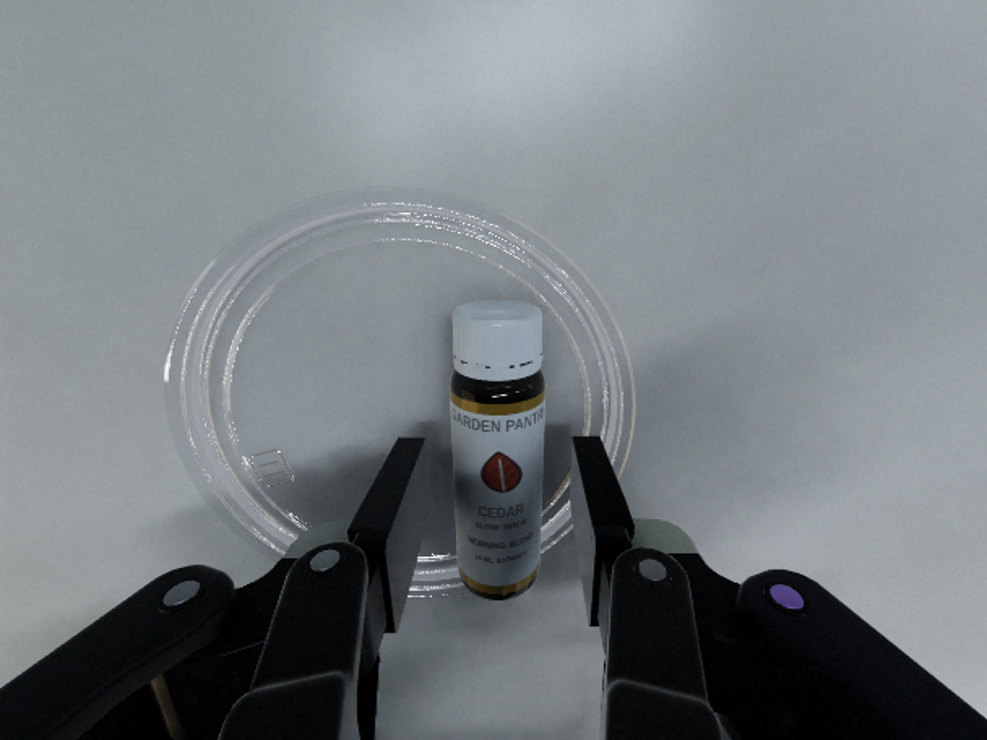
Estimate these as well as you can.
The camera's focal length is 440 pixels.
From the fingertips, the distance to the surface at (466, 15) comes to 0.11 meters.
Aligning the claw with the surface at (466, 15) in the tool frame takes 0.01 meters left and 0.11 meters up.
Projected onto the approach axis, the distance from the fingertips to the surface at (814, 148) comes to 0.02 meters.
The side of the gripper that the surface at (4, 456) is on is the left.
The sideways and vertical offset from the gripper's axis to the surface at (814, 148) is 0.08 meters right and 0.08 meters up.
